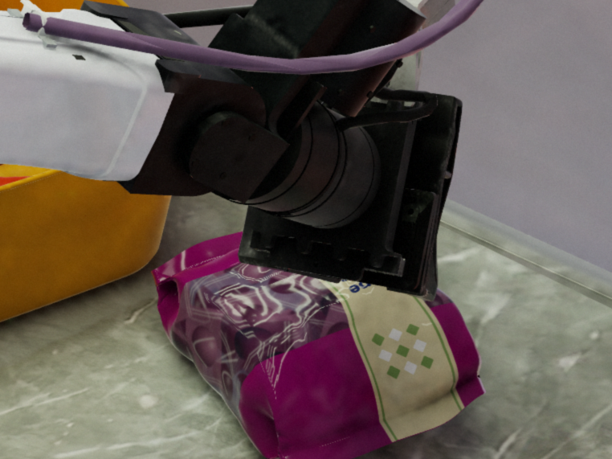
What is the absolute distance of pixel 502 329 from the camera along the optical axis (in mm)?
1422

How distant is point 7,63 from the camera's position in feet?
3.027

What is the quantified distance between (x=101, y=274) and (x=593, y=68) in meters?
0.319

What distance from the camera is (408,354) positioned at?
130.9cm

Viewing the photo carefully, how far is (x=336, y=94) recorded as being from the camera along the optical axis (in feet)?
3.492

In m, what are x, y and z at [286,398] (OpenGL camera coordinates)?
(-0.011, -0.091, -1.280)

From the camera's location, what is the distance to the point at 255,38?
1057 millimetres

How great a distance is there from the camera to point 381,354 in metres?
1.308

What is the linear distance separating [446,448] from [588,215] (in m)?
0.222

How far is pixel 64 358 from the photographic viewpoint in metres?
1.357

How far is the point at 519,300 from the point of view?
1.446m

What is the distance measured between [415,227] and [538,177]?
0.345 m

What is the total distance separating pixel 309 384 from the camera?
50.64 inches

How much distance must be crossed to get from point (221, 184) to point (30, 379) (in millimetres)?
352

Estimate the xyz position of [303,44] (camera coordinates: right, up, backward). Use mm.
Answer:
(-1, 81, -1043)

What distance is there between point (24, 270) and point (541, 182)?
345mm

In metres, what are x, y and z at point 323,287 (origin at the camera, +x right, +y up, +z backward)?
(0.010, -0.032, -1.323)

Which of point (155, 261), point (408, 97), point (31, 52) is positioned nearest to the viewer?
point (31, 52)

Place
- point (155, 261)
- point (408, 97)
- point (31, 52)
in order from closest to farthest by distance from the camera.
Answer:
1. point (31, 52)
2. point (408, 97)
3. point (155, 261)

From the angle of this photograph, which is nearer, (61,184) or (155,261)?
(61,184)

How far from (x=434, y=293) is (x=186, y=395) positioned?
7.06 inches

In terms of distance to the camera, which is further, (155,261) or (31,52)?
(155,261)
